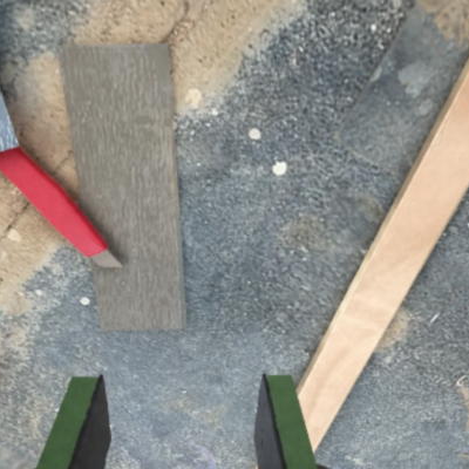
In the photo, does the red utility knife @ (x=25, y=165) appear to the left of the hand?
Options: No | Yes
Yes

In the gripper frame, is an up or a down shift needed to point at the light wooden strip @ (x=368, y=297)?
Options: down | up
down

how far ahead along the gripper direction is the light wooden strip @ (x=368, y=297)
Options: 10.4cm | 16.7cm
16.7cm

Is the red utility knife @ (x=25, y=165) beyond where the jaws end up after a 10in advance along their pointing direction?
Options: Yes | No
No

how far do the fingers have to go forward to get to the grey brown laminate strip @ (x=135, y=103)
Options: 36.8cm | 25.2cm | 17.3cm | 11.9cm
17.3cm

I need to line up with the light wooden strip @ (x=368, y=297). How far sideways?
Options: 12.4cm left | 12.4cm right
12.4cm right

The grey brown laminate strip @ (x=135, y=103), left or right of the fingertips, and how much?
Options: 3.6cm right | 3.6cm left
3.6cm left

